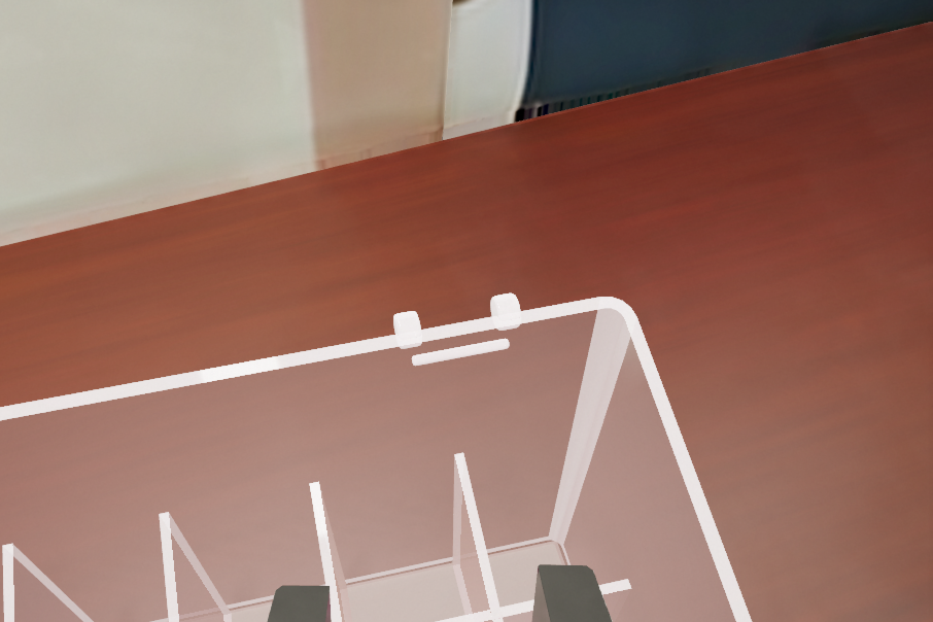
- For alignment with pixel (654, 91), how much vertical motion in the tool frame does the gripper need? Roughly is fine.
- Up: 4 centimetres
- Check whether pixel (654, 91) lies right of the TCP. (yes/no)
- Yes
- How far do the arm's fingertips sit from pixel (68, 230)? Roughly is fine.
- 23 centimetres
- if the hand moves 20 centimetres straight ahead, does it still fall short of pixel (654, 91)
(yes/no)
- Yes
